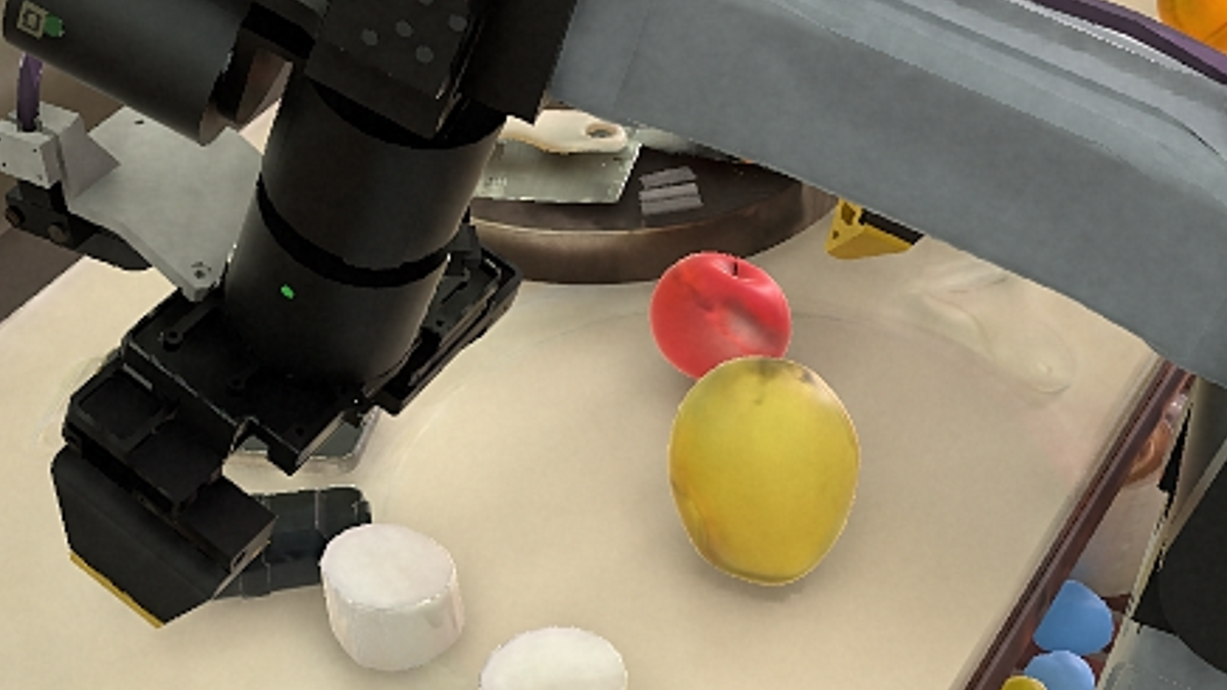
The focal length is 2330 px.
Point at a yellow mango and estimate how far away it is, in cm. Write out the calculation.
Location: (761, 437)
Edges: (740, 576), (783, 360)
Apparent size = sqrt((783 - 740)^2 + (576 - 360)^2) = 220 px
True size ≈ 10.4 cm
Depth = focal length * true size / apparent size = 2330 * 10.4 / 220 = 110.1 cm
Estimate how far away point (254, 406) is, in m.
0.648
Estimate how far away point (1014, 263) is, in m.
0.552
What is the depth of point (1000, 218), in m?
0.545
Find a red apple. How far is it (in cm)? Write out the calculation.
Location: (699, 305)
Edges: (650, 329), (781, 293)
Apparent size = sqrt((781 - 650)^2 + (329 - 293)^2) = 136 px
True size ≈ 7.1 cm
Depth = focal length * true size / apparent size = 2330 * 7.1 / 136 = 121.6 cm
